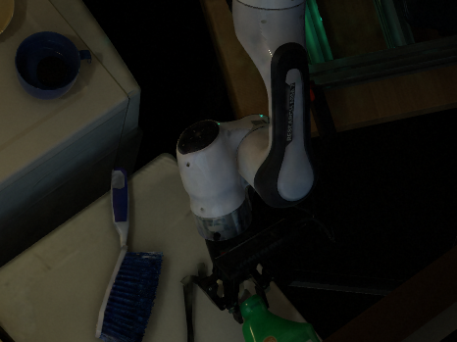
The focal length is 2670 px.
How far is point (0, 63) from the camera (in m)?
4.361
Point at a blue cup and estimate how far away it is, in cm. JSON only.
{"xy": [37, 43], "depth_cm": 435.5}
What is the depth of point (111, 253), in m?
4.349
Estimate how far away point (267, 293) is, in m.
4.343
